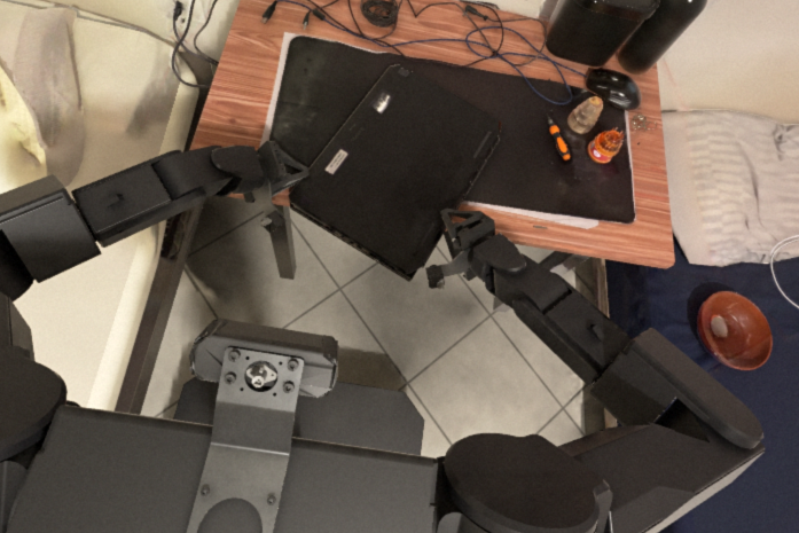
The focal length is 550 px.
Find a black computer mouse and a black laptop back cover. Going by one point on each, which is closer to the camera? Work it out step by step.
Black computer mouse: at (623, 88), depth ≈ 116.1 cm
Black laptop back cover: at (393, 210), depth ≈ 97.2 cm
Compare the depths: 97.2 < 116.1
Closer to the camera: black laptop back cover
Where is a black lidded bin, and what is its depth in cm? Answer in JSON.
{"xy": [595, 2], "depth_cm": 104.5}
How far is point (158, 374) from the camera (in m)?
1.561
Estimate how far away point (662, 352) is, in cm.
68.5
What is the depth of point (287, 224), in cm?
130.9
